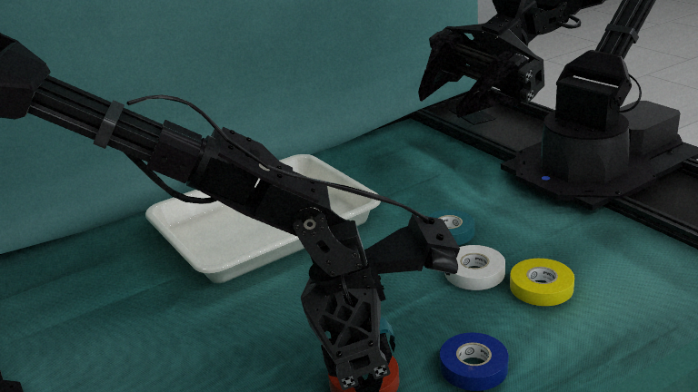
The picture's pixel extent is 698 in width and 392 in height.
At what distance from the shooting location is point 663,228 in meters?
0.998

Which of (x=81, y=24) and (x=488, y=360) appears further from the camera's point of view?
(x=81, y=24)

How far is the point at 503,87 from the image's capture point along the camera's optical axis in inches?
34.87

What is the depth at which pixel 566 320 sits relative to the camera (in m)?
0.851

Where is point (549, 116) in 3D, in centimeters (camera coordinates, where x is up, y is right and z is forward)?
(12.4, 31.2, 113.7)

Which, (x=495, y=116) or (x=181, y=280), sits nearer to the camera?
(x=181, y=280)

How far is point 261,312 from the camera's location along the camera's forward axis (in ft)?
2.989

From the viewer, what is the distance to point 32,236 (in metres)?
1.085

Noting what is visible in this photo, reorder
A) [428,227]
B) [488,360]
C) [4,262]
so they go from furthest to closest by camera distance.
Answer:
[4,262] > [488,360] > [428,227]

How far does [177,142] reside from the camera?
587mm

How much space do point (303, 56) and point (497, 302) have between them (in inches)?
23.15

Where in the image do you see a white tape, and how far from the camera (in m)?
(488, 262), 0.932 m

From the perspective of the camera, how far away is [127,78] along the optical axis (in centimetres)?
110.8

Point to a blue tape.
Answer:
(482, 348)

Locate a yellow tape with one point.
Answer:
(559, 293)

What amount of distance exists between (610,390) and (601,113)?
1.511 ft

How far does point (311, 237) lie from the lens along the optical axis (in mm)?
624

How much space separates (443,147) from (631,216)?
0.367 m

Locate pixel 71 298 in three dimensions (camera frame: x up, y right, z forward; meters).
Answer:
(-0.137, -0.369, 0.970)

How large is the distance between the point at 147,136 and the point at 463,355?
1.389 ft
